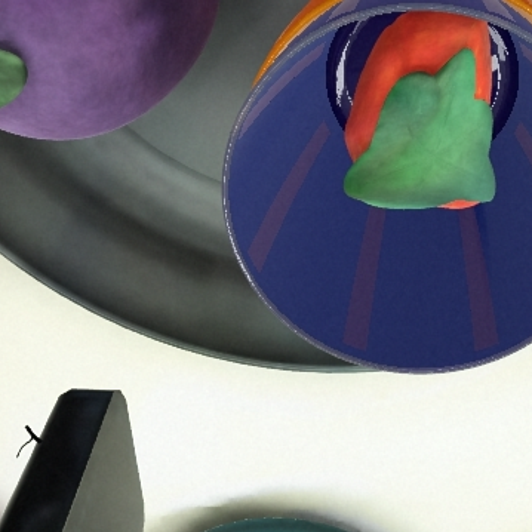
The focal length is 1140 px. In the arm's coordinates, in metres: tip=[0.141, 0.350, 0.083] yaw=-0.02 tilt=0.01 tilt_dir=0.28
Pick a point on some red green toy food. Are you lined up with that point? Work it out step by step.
Red green toy food: at (426, 95)
Where the gripper would land: (425, 103)
Offset right in the picture ≈ 0.000 m
Offset up in the picture ≈ 0.001 m
Picture right, in the arm's axes = (cos(yaw), sin(yaw)) = (cos(-0.02), sin(-0.02)) = (1.000, -0.020)
Picture up, in the arm's axes = (-sin(yaw), cos(yaw)) = (0.020, 1.000)
Move = offset right * picture right + offset up * picture up = 0.000 * (1.000, -0.020) + 0.001 * (0.020, 1.000) = (0.000, 0.001) m
Target = tip + move = (0.141, 0.350) + (0.000, 0.001) = (0.141, 0.351) m
Distance to move = sqrt(0.000^2 + 0.001^2) = 0.001 m
Lined up (within 0.02 m)? 0.001 < 0.02, so yes
